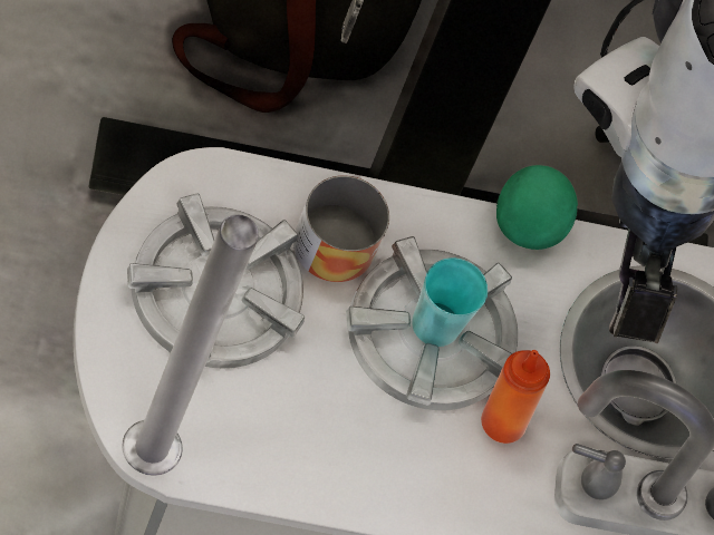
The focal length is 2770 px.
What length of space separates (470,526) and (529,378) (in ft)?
0.416

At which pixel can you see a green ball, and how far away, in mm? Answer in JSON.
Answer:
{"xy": [544, 194], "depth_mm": 2145}

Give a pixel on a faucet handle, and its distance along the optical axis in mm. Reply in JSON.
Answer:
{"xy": [599, 473], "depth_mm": 2064}

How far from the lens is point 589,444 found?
212.6cm

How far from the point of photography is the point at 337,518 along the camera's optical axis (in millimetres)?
2055

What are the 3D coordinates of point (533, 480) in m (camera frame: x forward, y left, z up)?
(2.102, -0.134, -0.162)

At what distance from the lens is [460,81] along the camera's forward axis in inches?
94.96

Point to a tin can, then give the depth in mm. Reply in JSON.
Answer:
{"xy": [354, 213], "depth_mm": 2164}

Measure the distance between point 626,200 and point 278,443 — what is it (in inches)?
13.67

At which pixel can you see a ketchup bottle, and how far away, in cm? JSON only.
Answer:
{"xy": [509, 414], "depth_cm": 207.0}

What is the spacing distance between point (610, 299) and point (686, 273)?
0.210 ft

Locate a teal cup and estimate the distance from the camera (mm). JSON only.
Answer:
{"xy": [440, 298], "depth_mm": 2131}

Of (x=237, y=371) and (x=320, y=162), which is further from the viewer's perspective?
(x=320, y=162)

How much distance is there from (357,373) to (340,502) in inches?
4.21

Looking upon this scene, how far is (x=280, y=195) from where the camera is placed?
2168 millimetres

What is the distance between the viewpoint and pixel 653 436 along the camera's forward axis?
2200 mm

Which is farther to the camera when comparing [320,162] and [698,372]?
[320,162]

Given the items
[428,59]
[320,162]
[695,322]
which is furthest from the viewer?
[320,162]

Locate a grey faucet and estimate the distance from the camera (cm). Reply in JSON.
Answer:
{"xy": [638, 385], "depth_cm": 197.5}

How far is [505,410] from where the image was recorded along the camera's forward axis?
6.784ft

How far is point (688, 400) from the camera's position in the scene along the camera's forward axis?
1.972 m

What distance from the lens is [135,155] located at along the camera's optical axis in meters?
2.631

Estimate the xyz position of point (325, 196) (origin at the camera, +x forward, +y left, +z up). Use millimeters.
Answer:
(2146, 25, 55)
